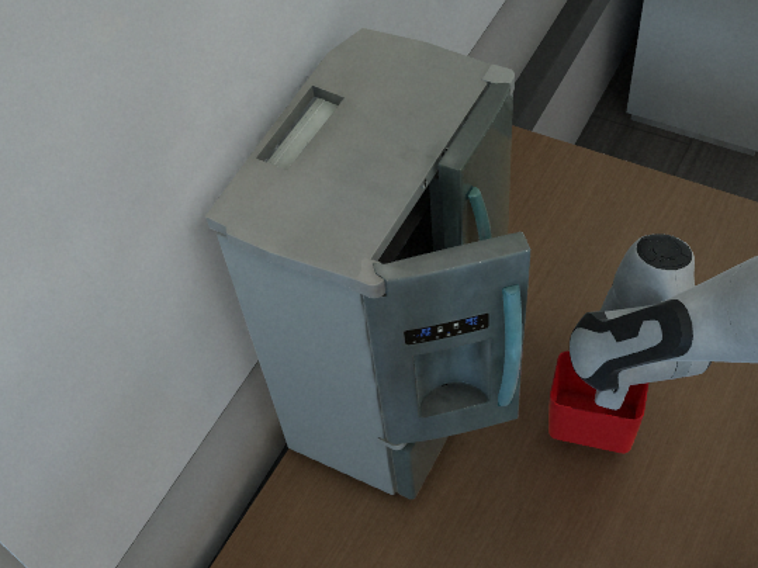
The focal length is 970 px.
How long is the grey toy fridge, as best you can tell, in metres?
0.673
